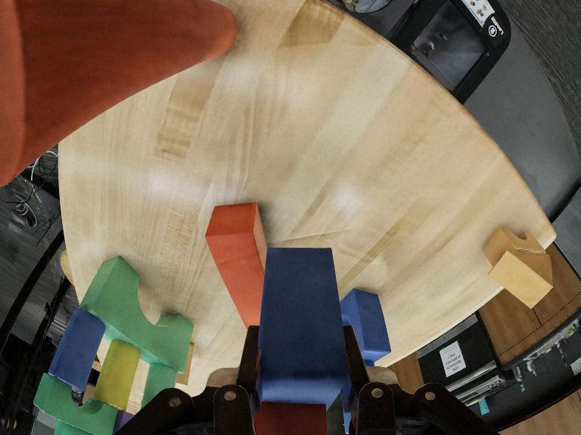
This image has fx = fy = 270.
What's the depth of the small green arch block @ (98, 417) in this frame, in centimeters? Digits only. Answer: 15.1
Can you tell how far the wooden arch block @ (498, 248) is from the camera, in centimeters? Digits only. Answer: 22.9
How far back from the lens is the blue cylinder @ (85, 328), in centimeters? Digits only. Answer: 18.1
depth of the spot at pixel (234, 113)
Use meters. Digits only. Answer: 0.167
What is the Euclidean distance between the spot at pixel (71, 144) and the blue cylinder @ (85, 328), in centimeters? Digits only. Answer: 16.8
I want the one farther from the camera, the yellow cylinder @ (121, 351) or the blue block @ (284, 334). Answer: yellow cylinder
